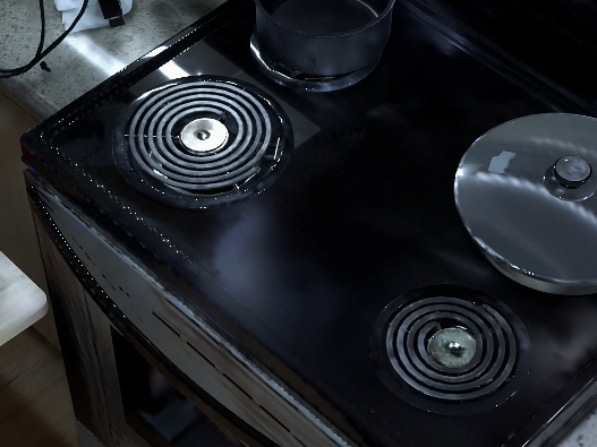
Input: What's the depth to the spot at pixel column 6, row 325?
Output: 1.85m
Input: Could you estimate how far the frying pan at pixel column 506, row 272 is from the camera?
Output: 1.72m
Input: Need depth of the spot at pixel column 139, row 106 from the camera.
Output: 1.95m
